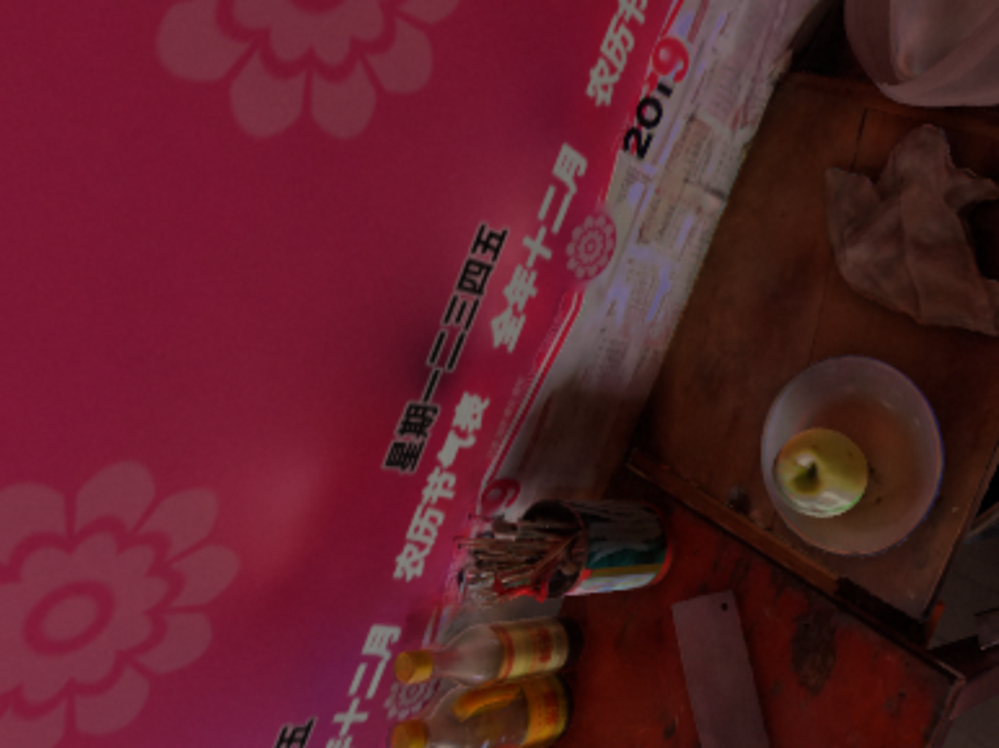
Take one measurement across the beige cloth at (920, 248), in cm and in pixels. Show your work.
Physical size ≈ 20.0 cm
Edge pixels: (903, 137), (933, 326)
Size in pixels = √((933 − 903)² + (326 − 137)²) = 191 px
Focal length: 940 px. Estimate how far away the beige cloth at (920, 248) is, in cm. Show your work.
Depth = focal length × physical size ÷ size in pixels = 940 × 20.0 ÷ 191 = 98.4 cm
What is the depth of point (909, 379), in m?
0.930
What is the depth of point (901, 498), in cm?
93.4
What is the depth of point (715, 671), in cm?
100.9
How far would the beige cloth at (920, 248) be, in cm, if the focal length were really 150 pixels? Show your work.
Depth = focal length × physical size ÷ size in pixels = 150 × 20.0 ÷ 191 = 15.7 cm
